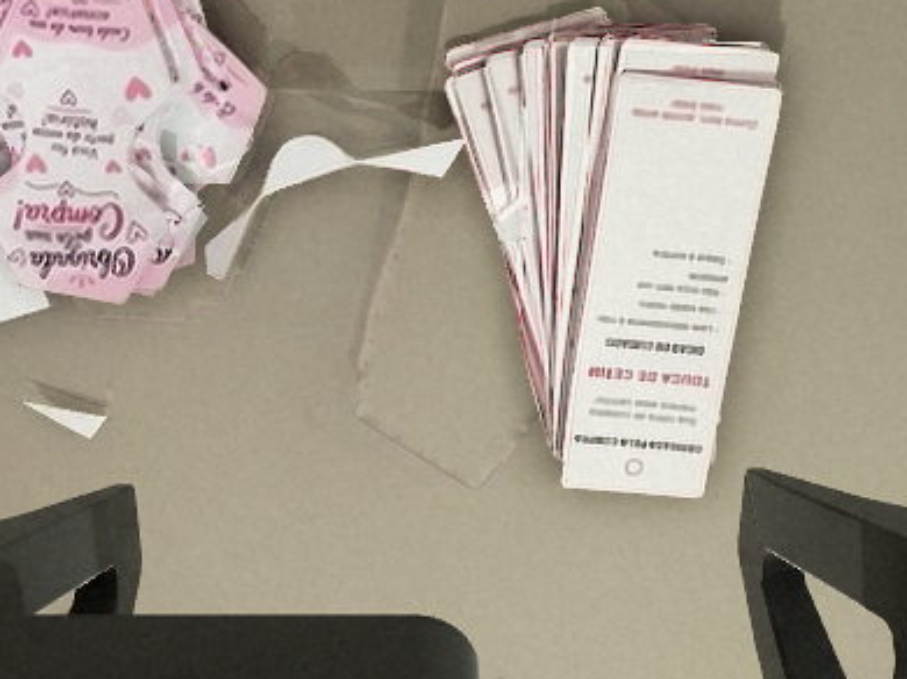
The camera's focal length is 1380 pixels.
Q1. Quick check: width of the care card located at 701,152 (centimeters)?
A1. Best guess: 4 cm.

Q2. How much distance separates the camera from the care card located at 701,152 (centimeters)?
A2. 36 cm, roughly.

